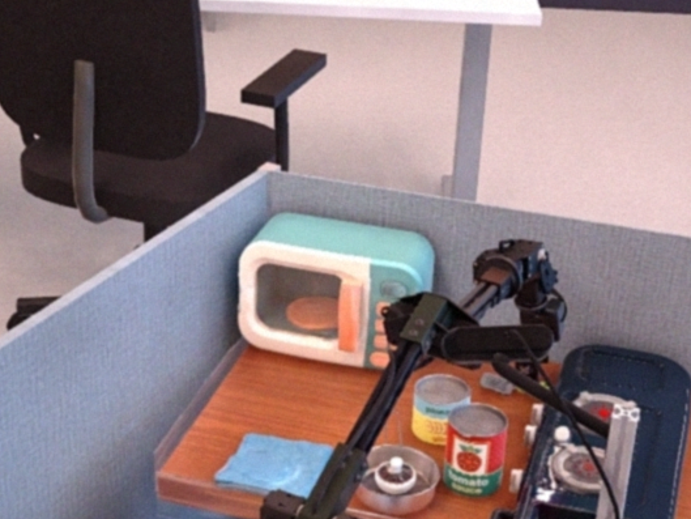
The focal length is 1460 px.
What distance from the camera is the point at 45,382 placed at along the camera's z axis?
155.3cm

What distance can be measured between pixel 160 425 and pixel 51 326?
11.91 inches

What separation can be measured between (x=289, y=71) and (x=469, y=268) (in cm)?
108.4

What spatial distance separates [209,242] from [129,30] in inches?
36.48

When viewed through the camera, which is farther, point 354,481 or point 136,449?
point 136,449

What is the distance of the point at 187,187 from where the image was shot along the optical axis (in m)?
2.847

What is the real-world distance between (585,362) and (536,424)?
0.416ft

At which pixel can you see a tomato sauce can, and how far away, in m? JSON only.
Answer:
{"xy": [476, 428], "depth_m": 1.592}

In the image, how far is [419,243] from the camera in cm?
181.8

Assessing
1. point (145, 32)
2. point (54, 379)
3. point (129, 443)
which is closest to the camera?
point (54, 379)

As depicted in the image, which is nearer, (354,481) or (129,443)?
(354,481)

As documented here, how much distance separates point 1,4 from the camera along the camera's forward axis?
267.6cm

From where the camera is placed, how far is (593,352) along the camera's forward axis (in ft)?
5.932

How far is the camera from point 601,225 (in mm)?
1773

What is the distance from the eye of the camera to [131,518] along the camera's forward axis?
5.877 feet

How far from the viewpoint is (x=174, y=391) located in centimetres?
180.5

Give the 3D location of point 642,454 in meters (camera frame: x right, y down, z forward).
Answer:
(0.329, 0.216, 1.619)

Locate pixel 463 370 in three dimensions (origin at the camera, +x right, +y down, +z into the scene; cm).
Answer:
(14.8, 14.0, 183.7)
